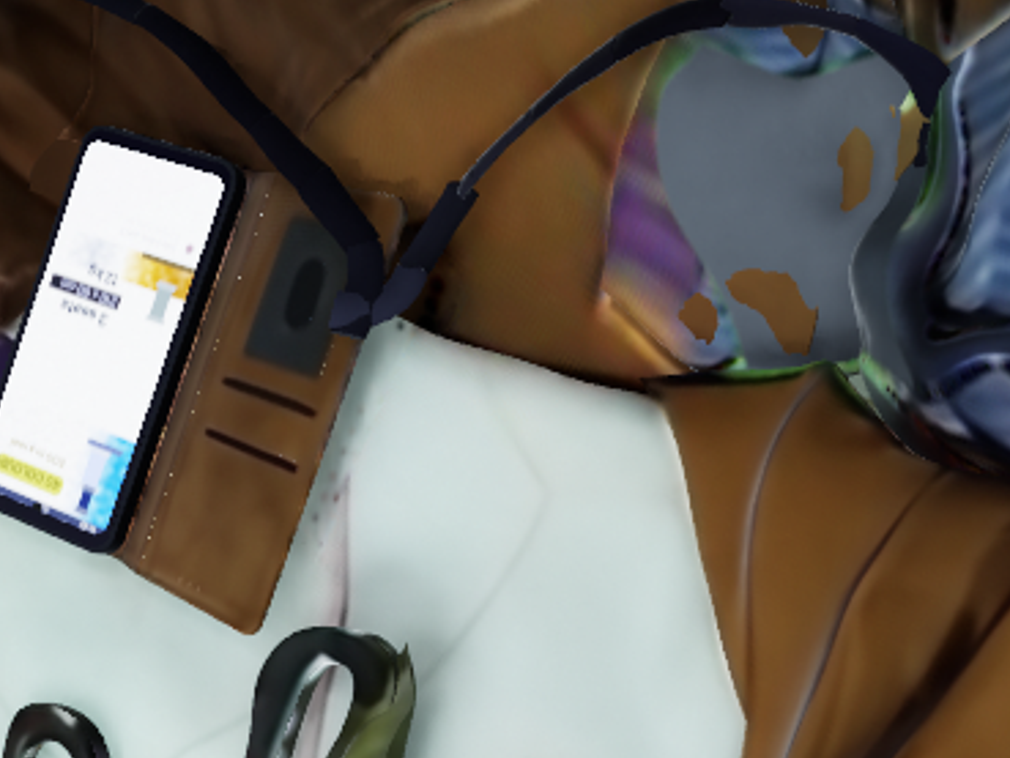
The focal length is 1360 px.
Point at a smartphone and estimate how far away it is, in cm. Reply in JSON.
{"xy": [132, 387], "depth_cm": 54.2}
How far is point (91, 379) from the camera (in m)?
0.550
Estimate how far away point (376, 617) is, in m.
0.492
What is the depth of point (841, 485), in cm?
35.1
